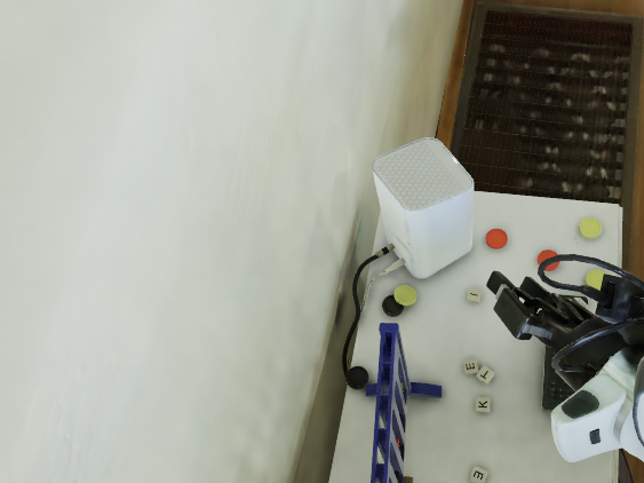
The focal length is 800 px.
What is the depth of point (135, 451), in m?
0.595
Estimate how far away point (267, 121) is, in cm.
78.4
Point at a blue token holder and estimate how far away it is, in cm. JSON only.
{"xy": [390, 417], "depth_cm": 81.7}
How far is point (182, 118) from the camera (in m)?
0.599
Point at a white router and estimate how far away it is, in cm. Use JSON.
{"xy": [420, 199], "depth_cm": 98.8}
